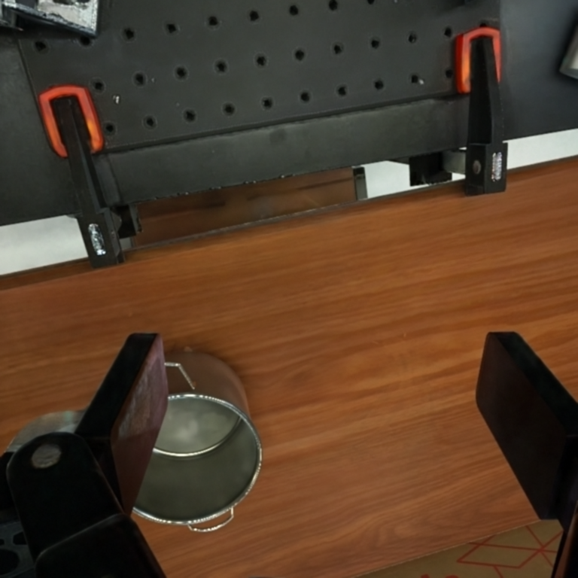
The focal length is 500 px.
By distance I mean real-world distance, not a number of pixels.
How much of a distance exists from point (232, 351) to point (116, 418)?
281mm

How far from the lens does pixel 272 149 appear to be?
1.135ft

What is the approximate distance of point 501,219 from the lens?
375 mm

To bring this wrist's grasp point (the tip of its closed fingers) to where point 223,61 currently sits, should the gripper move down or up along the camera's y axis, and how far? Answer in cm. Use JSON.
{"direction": "up", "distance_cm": 15.6}

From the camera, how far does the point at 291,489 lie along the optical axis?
42.1cm

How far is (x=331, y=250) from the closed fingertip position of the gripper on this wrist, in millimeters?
229

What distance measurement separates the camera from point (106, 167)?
0.33 m

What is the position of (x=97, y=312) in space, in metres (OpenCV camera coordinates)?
(-0.131, 0.016, 0.340)

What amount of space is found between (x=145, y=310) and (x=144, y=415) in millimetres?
249

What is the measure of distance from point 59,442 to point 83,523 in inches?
0.72

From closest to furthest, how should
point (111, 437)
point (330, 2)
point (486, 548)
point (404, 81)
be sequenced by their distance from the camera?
point (111, 437)
point (330, 2)
point (404, 81)
point (486, 548)

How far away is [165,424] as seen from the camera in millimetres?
374

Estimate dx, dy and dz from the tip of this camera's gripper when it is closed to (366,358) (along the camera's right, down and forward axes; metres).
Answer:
(0.054, 0.041, 0.260)

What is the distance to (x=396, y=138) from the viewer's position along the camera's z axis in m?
0.36

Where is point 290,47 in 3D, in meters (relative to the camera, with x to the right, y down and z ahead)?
(0.001, -0.153, 0.316)

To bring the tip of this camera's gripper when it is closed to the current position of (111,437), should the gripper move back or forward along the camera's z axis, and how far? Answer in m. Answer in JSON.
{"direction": "back", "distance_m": 0.047}

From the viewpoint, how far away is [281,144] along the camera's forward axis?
1.135 ft

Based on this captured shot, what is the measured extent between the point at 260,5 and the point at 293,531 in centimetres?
40.9

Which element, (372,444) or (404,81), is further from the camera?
(372,444)

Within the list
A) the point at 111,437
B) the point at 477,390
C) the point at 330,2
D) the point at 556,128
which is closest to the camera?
the point at 111,437

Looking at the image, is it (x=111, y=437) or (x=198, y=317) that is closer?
(x=111, y=437)

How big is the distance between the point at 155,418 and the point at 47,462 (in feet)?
0.13

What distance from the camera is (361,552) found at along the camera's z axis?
460 millimetres

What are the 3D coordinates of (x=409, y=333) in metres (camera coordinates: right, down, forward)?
(0.095, 0.035, 0.392)

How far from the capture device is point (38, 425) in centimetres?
9.2

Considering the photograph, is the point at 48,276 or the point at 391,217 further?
the point at 391,217

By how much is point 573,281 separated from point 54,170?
0.40m
